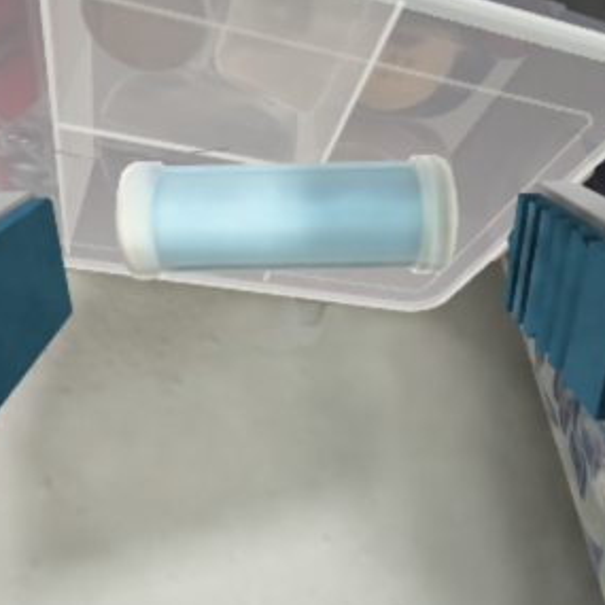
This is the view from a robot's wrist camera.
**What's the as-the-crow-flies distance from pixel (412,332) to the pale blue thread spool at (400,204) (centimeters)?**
7.8cm

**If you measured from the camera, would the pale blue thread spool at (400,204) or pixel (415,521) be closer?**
The pale blue thread spool at (400,204)

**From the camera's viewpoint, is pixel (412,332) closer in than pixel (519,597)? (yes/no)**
No

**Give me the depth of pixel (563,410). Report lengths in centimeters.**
12.8cm

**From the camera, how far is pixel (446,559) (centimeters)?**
13.6cm

